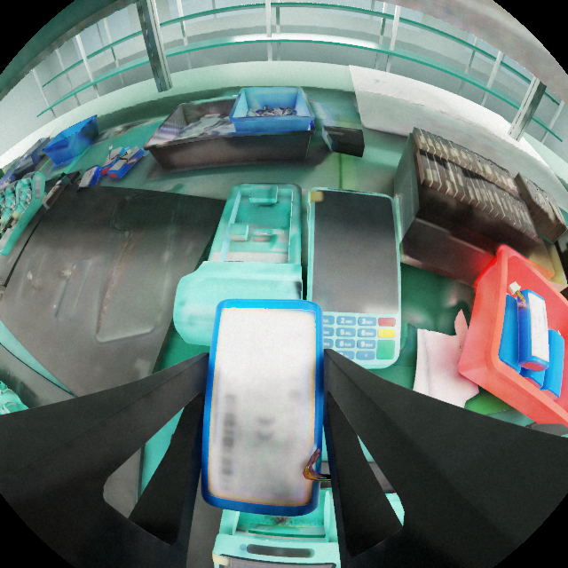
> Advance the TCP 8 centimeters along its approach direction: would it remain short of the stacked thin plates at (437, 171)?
Yes.
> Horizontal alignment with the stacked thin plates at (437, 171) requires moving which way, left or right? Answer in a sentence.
Measured against the claw, the stacked thin plates at (437, 171) lies right.
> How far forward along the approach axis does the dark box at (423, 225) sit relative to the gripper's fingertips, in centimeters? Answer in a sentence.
The approach-axis offset between the TCP and the dark box at (423, 225) is 11.6 centimeters.
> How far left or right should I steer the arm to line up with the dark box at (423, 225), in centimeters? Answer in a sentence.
The sideways correction needed to align the end effector with the dark box at (423, 225) is 12.3 centimeters to the right.
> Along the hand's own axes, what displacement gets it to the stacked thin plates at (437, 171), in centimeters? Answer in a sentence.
It's 15.1 centimeters to the right, 9.5 centimeters up and 13.8 centimeters forward.
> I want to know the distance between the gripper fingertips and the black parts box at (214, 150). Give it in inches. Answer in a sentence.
From the fingertips, the distance to the black parts box at (214, 150) comes to 12.0 inches.
